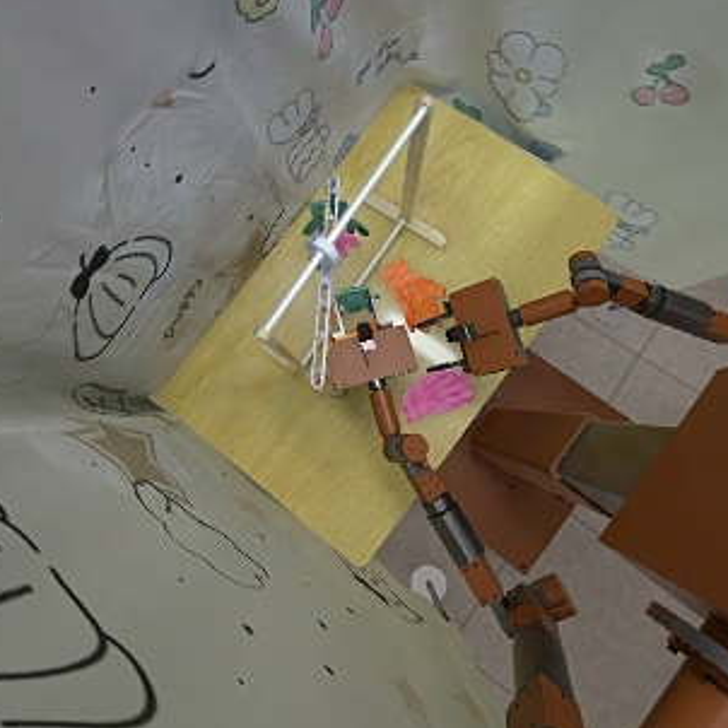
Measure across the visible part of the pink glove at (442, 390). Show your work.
Physical span ~ 15.3 cm
Edge pixels: (400, 403), (467, 384)
Span in pixels = sqrt((467 - 400)**2 + (403 - 384)**2) = 70 px
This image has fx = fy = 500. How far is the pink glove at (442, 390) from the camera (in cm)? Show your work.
Depth = focal length * physical span / span in pixels = 500 * 15.3 / 70 = 109.3 cm
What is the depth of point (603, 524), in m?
1.703
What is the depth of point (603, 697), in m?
1.623
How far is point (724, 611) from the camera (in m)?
0.411
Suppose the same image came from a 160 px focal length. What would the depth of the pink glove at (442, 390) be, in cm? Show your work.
Depth = focal length * physical span / span in pixels = 160 * 15.3 / 70 = 35.0 cm
